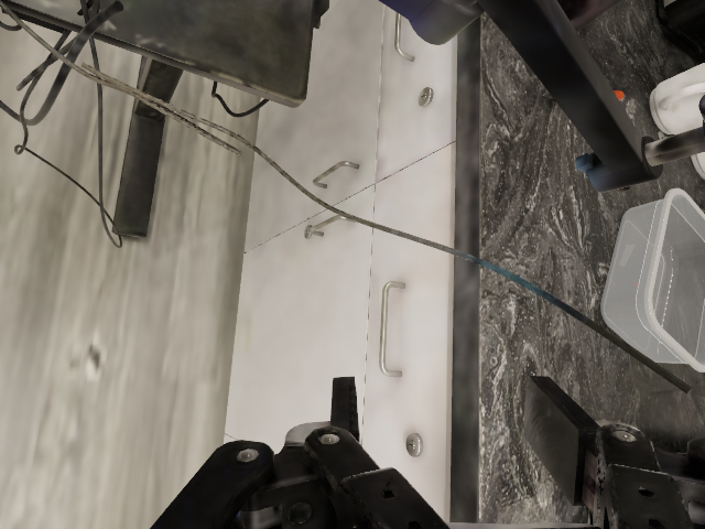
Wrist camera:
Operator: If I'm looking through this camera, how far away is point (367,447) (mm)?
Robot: 594 mm
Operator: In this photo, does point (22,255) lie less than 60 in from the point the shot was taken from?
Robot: Yes
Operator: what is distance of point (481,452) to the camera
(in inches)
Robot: 17.1 in
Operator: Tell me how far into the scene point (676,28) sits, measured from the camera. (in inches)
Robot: 28.6 in
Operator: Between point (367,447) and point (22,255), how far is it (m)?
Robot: 0.855 m
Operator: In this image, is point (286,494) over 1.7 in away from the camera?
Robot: Yes
